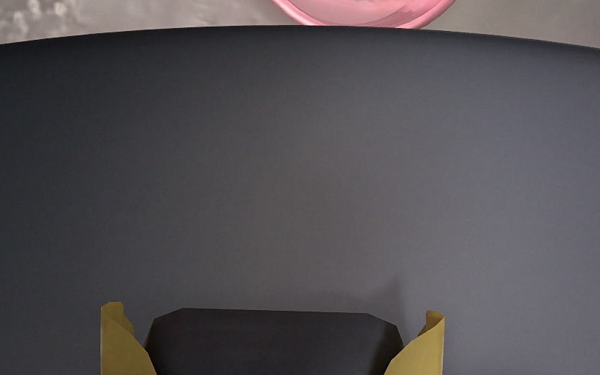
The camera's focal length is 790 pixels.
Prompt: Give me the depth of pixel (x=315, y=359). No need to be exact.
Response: 15 cm.

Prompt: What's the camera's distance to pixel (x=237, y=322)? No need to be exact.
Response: 15 cm.

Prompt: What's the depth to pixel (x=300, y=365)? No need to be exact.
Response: 14 cm.

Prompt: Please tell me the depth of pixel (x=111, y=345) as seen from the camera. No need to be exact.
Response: 14 cm.

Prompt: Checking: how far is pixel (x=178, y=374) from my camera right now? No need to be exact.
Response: 14 cm.

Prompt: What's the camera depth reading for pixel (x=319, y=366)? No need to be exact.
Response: 14 cm.

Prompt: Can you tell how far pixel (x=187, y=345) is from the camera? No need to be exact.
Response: 15 cm.

